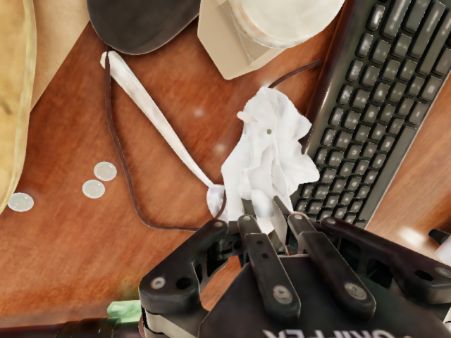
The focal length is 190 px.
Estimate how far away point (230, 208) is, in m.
0.169
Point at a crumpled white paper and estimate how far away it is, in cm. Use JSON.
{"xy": [280, 170], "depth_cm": 15.7}
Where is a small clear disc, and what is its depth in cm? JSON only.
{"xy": [27, 202], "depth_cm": 17.2}
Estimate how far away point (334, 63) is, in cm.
15.9
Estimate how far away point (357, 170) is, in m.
0.203
